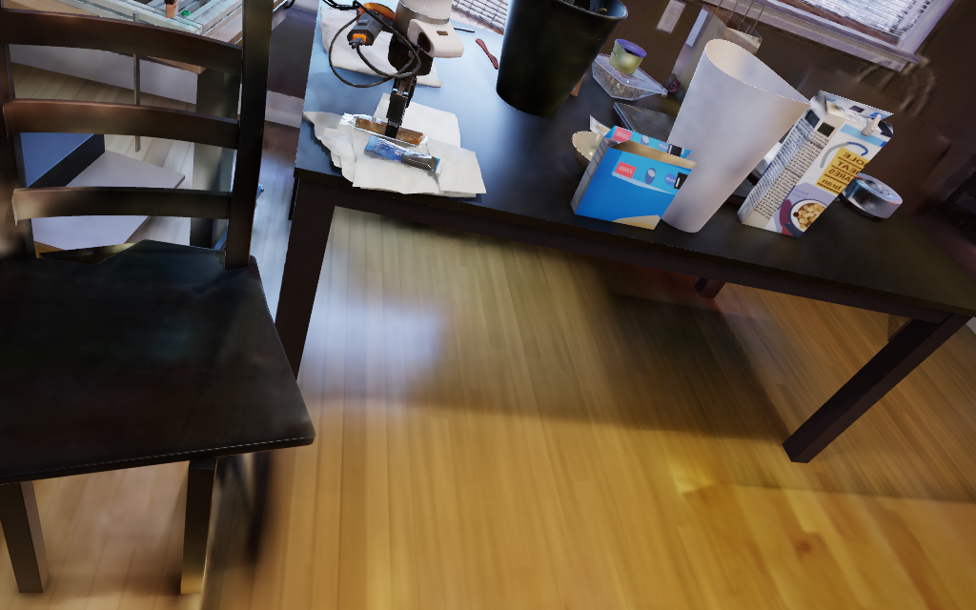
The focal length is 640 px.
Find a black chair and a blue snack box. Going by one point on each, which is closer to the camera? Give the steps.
Black chair: pixel (143, 321), depth ~ 110.8 cm
Blue snack box: pixel (636, 194), depth ~ 124.4 cm
Comparison: 110.8 < 124.4
Answer: black chair
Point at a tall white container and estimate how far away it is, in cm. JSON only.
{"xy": [746, 120], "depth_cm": 116.4}
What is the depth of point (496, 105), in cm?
151.4
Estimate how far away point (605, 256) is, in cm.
138.4
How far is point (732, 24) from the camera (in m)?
1.925
